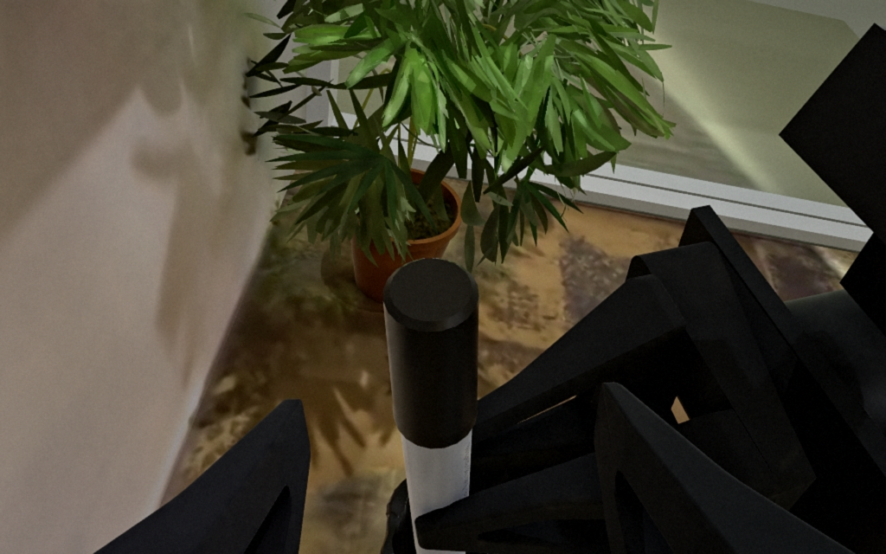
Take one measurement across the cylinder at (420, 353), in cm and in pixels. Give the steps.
Real span ≈ 1.6 cm
Edges: (388, 353), (478, 353)
Apparent span = 478 − 388 = 90 px
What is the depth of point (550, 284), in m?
1.31
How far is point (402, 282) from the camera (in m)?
0.11
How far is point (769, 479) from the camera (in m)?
0.13
